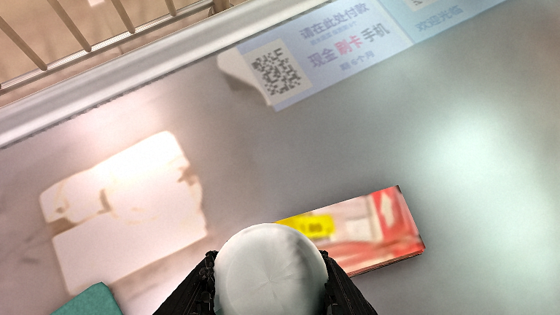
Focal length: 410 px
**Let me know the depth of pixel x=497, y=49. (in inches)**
around 14.6 in

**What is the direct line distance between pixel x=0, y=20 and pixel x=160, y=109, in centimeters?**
around 97.3 cm

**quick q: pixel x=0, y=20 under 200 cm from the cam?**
yes

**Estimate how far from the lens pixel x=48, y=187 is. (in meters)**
around 0.328 m

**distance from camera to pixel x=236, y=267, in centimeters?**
around 7.8 cm

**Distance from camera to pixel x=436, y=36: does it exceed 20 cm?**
yes

